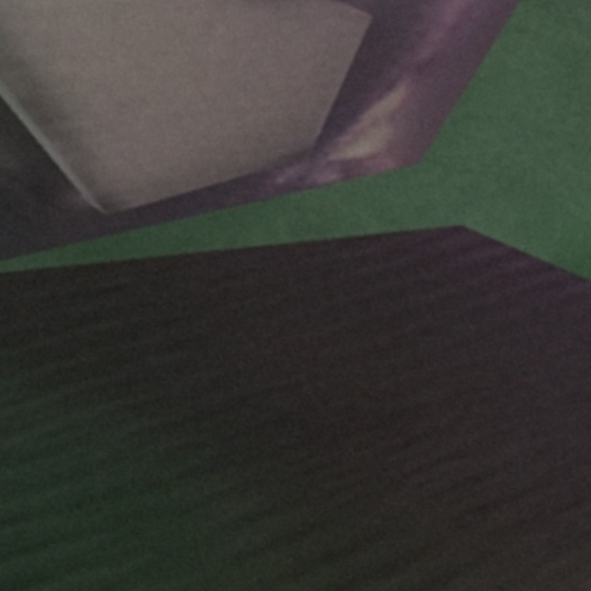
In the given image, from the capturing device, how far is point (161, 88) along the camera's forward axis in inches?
4.49

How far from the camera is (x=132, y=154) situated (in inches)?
5.46

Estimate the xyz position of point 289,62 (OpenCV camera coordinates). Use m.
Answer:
(-0.003, -0.066, 0.113)

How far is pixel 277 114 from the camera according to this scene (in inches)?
5.26

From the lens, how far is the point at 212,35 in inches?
3.93

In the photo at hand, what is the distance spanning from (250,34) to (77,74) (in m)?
0.042

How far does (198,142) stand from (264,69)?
0.036m

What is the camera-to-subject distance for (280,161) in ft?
0.524

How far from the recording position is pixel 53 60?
0.099 metres

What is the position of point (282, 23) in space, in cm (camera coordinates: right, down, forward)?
(-0.5, -6.9, 10.0)

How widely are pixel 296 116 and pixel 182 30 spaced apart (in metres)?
0.048

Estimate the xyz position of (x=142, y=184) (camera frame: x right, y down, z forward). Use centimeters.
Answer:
(-5.2, -4.2, 15.5)

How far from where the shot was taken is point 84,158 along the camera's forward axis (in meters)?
0.136

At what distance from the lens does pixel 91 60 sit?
10.1 cm

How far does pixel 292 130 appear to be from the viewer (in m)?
0.143

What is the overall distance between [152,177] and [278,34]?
7.0 centimetres
